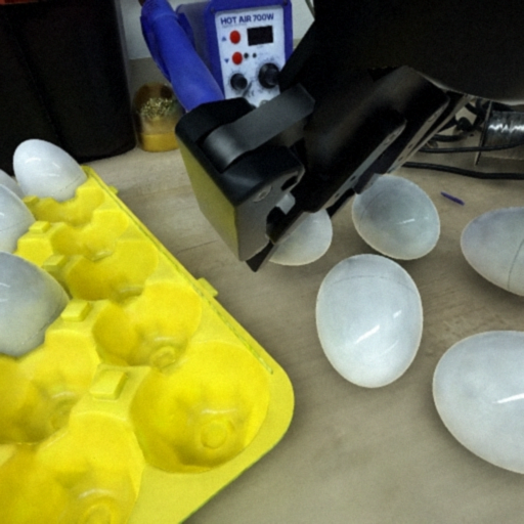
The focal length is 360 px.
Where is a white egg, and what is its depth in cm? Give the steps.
Pixel: (43, 173)
Opposite edges: (45, 197), (54, 145)
Apparent span = √((54 - 45)² + (197 - 145)²) = 53 px
Actual span ≈ 3.9 cm
Distance from the camera = focal length × actual span / apparent span = 360 × 3.9 / 53 = 26.5 cm
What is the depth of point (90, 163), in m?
0.414
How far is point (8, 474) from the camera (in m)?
0.112
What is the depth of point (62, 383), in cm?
15.9
